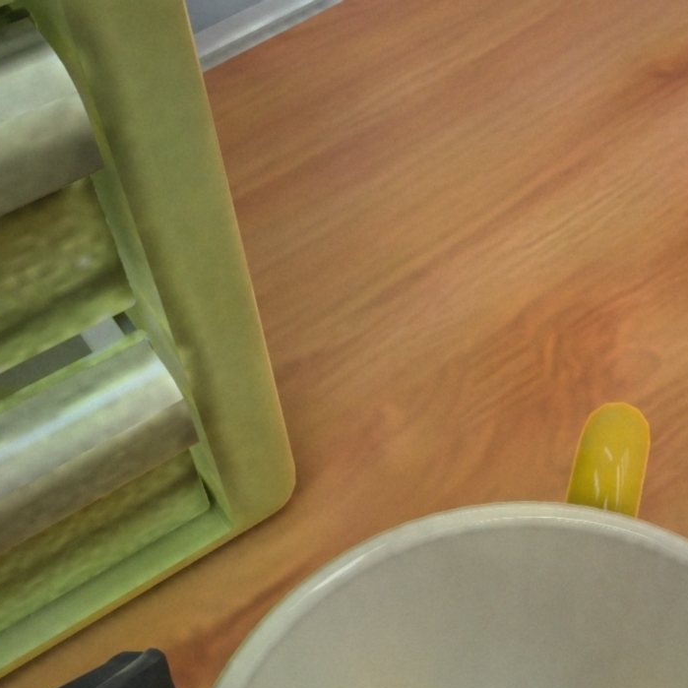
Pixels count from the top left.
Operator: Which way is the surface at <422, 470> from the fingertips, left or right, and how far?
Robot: Looks like 22 millimetres to the left.
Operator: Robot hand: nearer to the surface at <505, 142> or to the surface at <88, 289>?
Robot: My pick is the surface at <88, 289>.
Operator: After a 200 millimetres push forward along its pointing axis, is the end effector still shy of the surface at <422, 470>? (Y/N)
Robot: N
